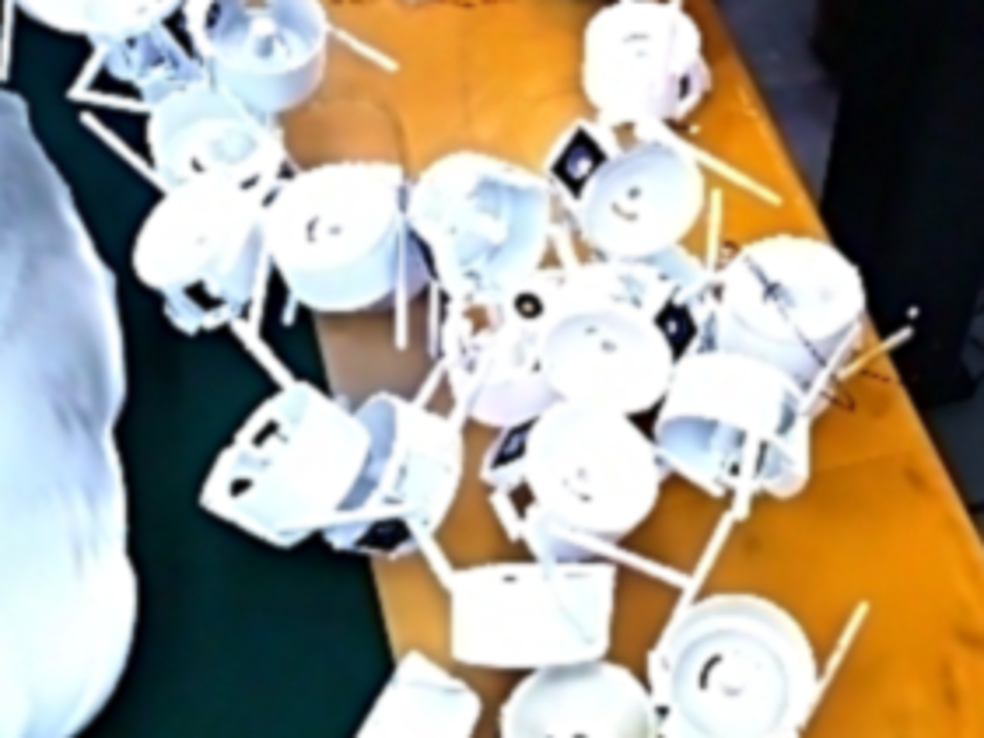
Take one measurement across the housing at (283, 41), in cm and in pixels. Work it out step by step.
Real size ≈ 10.8 cm
Opposite edges: (227, 102), (318, 5)
Size in pixels = √((318 - 227)² + (102 - 5)²) = 133 px
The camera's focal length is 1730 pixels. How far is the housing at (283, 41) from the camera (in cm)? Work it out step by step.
Distance = focal length × real size / size in pixels = 1730 × 10.8 / 133 = 140.5 cm
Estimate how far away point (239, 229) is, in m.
1.219
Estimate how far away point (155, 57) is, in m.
1.479
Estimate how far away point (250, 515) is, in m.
1.109
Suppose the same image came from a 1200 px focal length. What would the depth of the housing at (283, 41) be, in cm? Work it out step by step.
Distance = focal length × real size / size in pixels = 1200 × 10.8 / 133 = 97.4 cm
